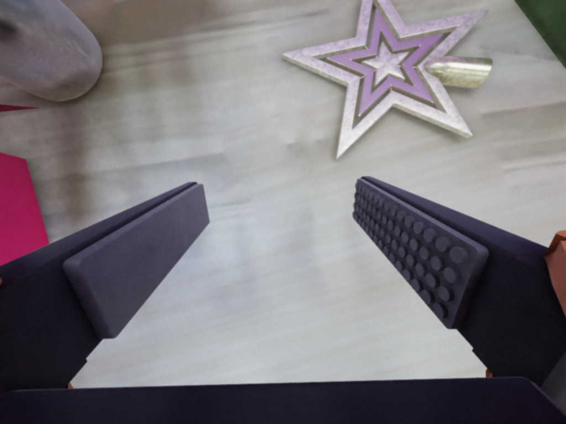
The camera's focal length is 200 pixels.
Quick one: lateral offset from the jaws to the star tree topper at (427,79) (m)? Answer: 0.107m right
Quick one: lateral offset from the jaws to the surface at (10,71) (m)? Answer: 0.177m left
Quick one: lateral offset from the jaws to the surface at (528,16) (m)? Answer: 0.193m right
Quick one: lateral offset from the jaws to the surface at (371,35) (m)? Answer: 0.069m right
How much up or down, in gripper terms, separates the jaws' aim from the star tree topper (m)? Answer: 0.068m up
From the wrist camera's point of view, how high or low is the surface at (371,35) relative to the gripper's aim (m)? Answer: 0.100m up
